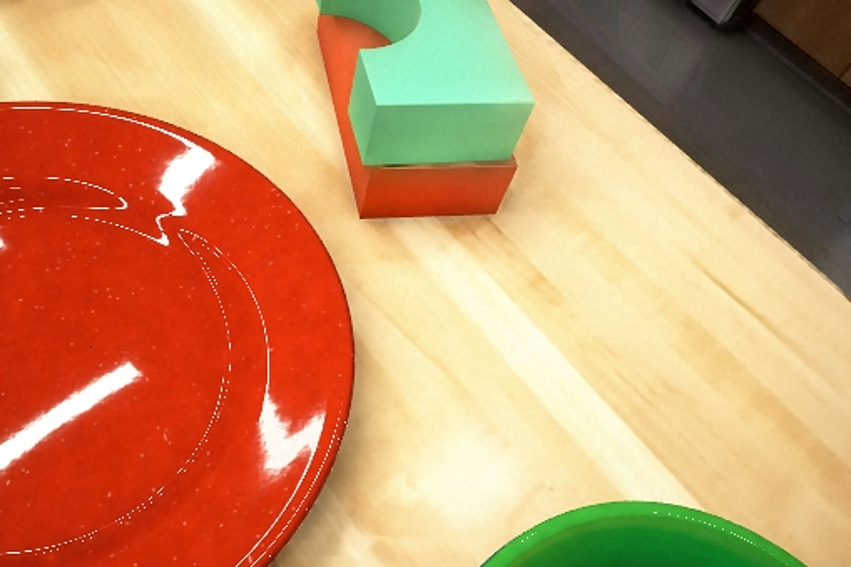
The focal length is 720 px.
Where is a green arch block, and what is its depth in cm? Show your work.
Position in the image: (435, 59)
Edges: (352, 82), (523, 76)
Size in the image = sqrt((523 - 352)^2 + (82 - 76)^2) = 171 px
True size ≈ 7.8 cm
Distance = focal length * true size / size in the image = 720 * 7.8 / 171 = 32.8 cm
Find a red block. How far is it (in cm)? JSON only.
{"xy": [397, 186], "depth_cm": 34.6}
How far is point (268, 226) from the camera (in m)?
0.322
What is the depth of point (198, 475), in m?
0.271
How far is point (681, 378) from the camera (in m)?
0.343
